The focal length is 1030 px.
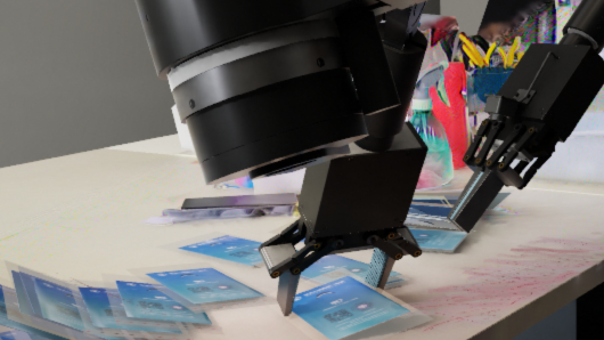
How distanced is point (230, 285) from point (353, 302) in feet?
0.53

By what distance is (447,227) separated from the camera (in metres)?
1.30

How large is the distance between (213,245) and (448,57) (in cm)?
83.8

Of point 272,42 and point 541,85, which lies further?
point 541,85

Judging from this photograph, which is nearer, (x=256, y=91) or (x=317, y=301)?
(x=256, y=91)

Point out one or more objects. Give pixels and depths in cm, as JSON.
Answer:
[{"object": "black phone", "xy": [219, 207], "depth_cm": 143.8}, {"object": "yellow handled pliers", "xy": [507, 57], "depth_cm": 190.8}, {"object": "blue card", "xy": [55, 302], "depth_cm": 94.7}]

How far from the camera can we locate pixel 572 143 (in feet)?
5.03

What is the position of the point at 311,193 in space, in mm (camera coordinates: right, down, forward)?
(9, 21, 910)

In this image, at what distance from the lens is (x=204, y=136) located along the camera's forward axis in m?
0.42

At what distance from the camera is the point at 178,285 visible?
3.569ft

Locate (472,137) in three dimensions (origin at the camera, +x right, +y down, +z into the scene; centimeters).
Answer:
(28.9, -5.5, 176.0)

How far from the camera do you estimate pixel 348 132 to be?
0.42 m

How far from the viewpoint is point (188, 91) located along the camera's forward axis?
42.3cm

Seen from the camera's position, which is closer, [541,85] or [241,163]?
[241,163]

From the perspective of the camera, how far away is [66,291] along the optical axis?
101.0cm

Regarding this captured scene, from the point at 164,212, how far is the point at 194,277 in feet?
1.05

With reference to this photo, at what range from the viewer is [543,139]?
1.05 meters

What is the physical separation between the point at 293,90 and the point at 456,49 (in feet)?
5.83
